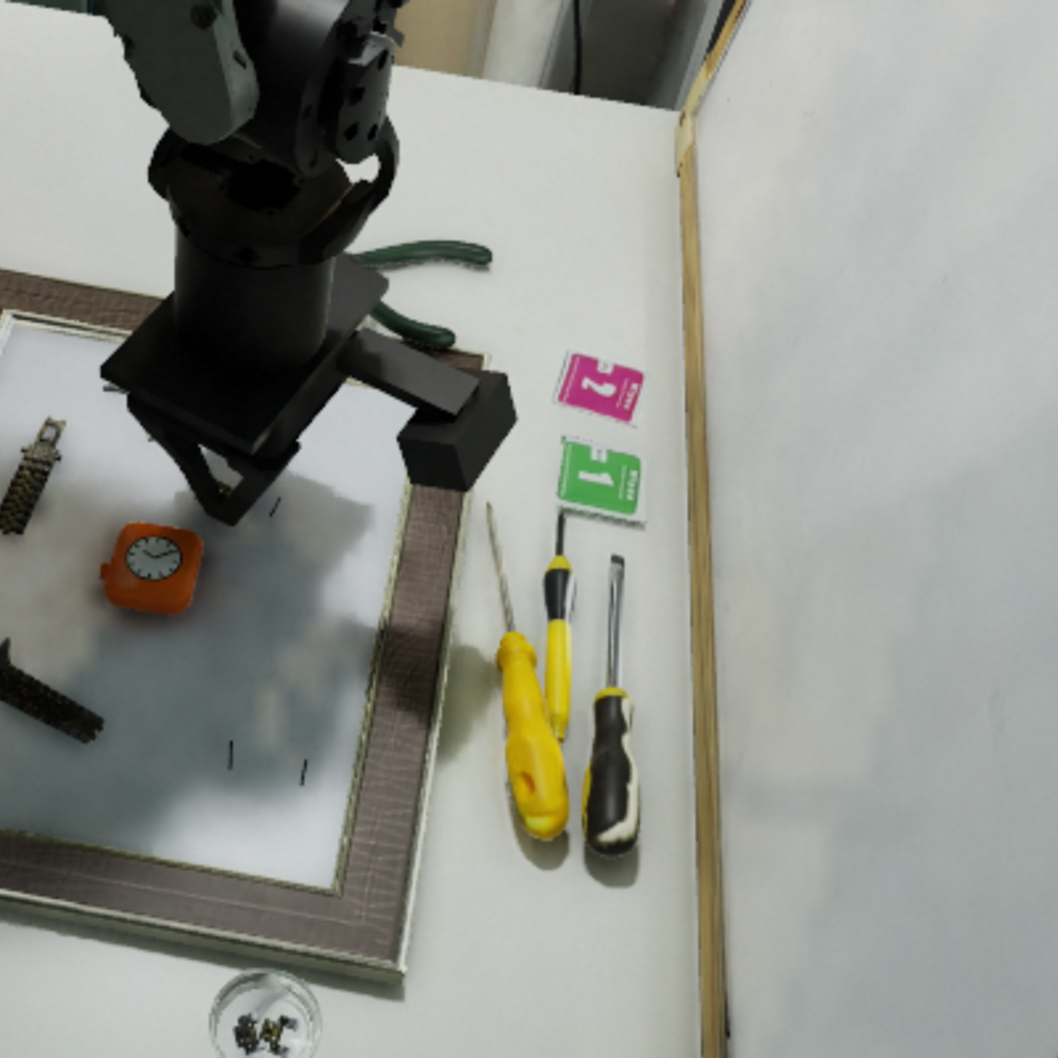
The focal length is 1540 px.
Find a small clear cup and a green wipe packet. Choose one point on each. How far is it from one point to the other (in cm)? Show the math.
Small clear cup: pixel (252, 987), depth ≈ 53.3 cm
Green wipe packet: pixel (614, 474), depth ≈ 69.7 cm
Offset in the image plane ≈ 24.0 cm
Depth offset = 69.7 - 53.3 = 16.4 cm
Distance = √(offset in the image plane² + depth offset²) = √(24.0² + 16.4²) = 29.1 cm
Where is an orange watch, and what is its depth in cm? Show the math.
Pixel: (165, 572)
Edge pixels: (111, 561), (197, 575)
Size in the image = √((197 - 111)² + (575 - 561)²) = 87 px
Physical size ≈ 3.6 cm
Depth = focal length × physical size / size in the image = 1540 × 3.6 / 87 = 63.7 cm
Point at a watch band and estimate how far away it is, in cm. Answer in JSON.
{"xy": [22, 683], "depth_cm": 59.5}
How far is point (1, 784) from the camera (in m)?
0.57
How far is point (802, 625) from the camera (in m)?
0.54
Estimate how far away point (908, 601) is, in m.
0.47
